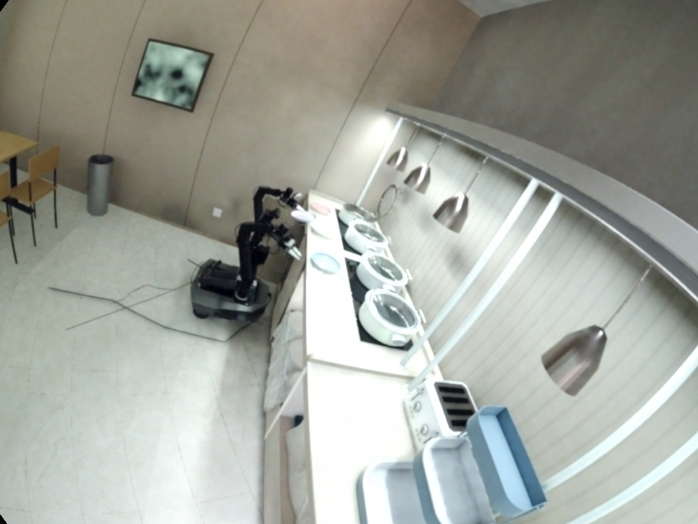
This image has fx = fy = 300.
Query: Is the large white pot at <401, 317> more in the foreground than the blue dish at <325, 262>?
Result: Yep.
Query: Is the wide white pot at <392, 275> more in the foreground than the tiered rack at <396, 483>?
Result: Nope.
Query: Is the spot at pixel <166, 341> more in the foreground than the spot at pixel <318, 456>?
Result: Nope.
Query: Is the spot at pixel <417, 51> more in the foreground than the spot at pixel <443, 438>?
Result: Nope.
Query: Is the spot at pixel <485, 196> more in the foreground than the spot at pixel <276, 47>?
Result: Yep.
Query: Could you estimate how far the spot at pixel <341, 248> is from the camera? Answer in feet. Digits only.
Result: 7.2
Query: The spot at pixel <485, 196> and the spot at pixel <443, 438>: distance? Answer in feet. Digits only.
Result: 4.2
